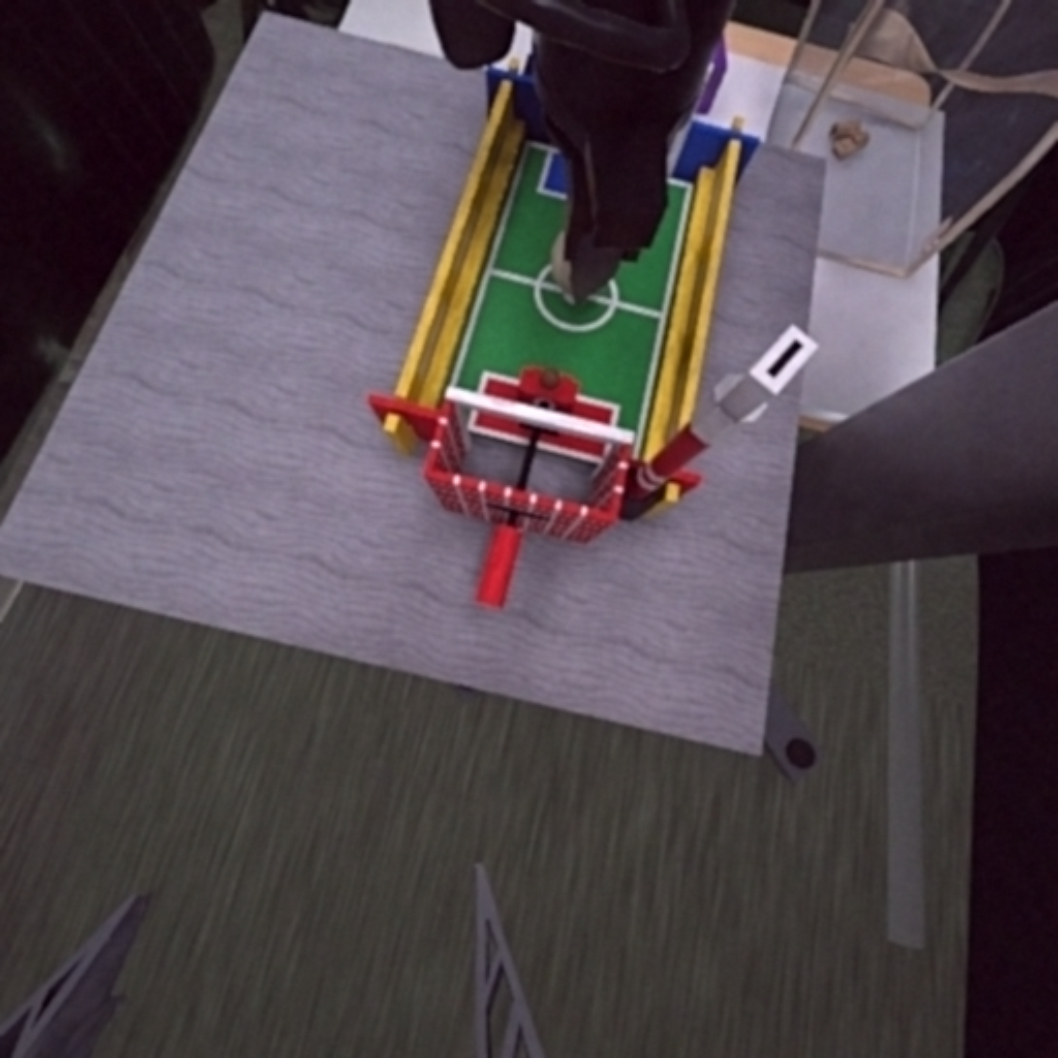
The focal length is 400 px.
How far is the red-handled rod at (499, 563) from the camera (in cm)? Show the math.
True span ≈ 4.9 cm
Opposite edges: (488, 605), (514, 510)
Span in the image = √((514 − 488)² + (605 − 510)²) = 98 px
Depth = focal length × true span / span in the image = 400 × 4.9 / 98 = 20.0 cm
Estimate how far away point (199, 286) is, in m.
0.27
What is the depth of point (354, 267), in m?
0.28
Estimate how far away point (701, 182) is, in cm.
28.5
